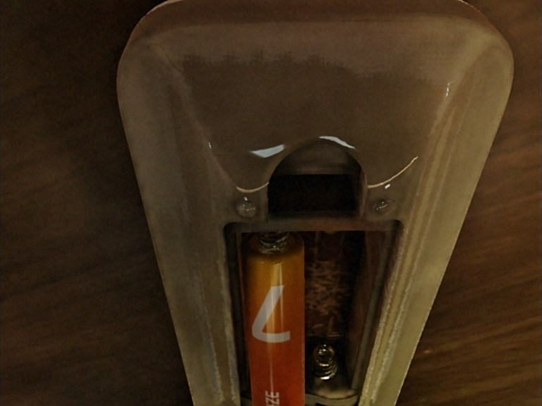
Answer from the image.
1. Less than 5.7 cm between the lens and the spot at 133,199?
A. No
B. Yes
A
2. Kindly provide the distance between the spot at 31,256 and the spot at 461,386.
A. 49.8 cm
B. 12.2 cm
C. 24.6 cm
B
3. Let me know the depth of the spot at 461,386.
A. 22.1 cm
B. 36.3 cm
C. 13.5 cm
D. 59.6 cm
C
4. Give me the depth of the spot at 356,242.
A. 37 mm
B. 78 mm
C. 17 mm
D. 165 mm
B
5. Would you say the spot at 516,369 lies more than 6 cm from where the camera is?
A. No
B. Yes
B
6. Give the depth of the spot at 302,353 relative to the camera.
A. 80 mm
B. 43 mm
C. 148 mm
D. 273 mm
A
